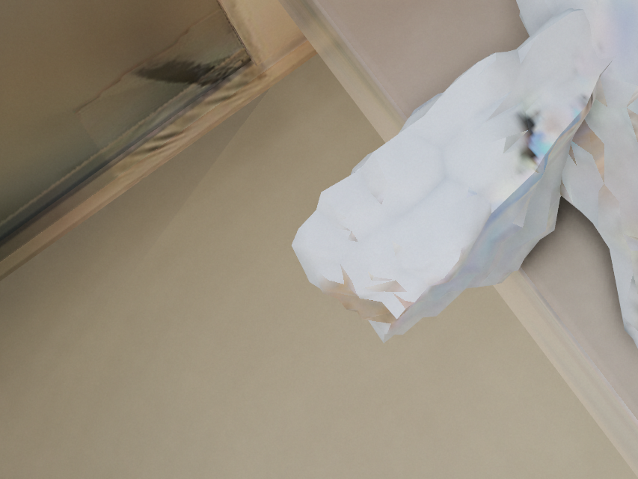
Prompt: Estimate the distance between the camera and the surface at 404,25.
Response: About 24.4 cm.

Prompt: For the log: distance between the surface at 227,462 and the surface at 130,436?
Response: Roughly 4.0 cm in a straight line.

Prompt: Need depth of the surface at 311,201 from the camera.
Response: About 45.7 cm from the camera.

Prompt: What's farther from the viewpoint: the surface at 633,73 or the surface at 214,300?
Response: The surface at 214,300 is more distant.

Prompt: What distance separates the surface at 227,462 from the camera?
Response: Depth: 44.3 cm.

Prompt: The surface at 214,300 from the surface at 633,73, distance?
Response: Around 27.7 cm.

